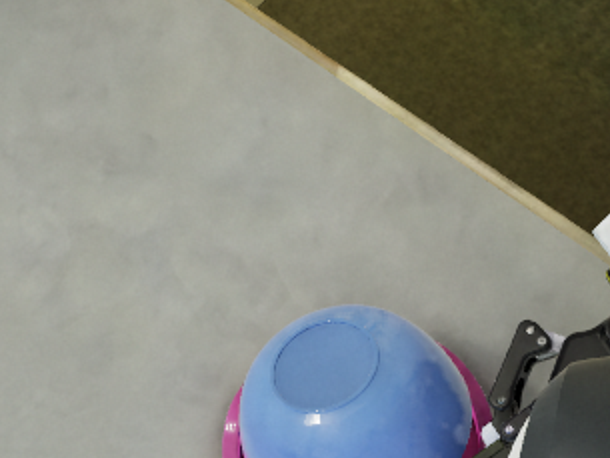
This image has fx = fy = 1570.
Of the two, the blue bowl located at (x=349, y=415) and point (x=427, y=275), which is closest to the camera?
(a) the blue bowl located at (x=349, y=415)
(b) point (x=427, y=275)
a
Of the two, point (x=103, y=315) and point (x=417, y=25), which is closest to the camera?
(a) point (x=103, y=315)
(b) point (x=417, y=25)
a
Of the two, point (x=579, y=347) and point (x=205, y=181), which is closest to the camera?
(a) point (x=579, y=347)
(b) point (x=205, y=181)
a
